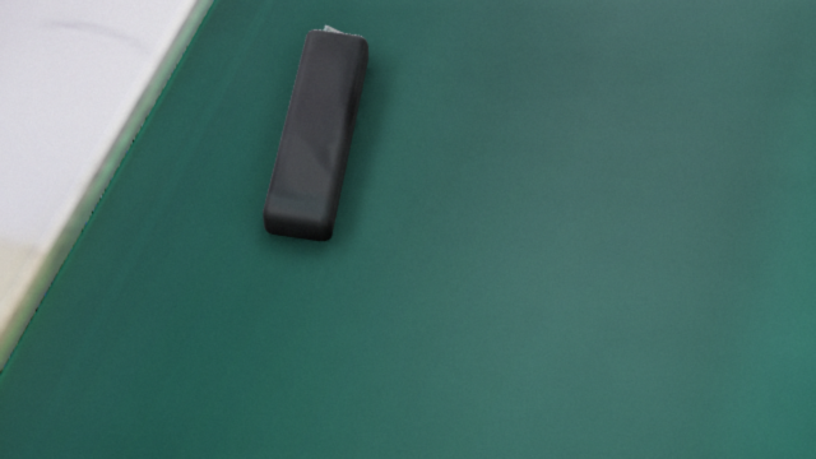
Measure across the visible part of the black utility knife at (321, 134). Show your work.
True size ≈ 2.4 cm
Edges: (283, 126), (351, 141)
Apparent size = √((351 − 283)² + (141 − 126)²) = 70 px
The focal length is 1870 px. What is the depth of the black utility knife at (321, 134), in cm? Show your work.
Distance from the camera = focal length × true size / apparent size = 1870 × 2.4 / 70 = 64.1 cm
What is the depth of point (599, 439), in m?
0.562
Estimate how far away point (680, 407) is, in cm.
57.4
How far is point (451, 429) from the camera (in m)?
0.561
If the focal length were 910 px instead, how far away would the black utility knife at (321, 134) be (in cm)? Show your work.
Distance from the camera = focal length × true size / apparent size = 910 × 2.4 / 70 = 31.2 cm
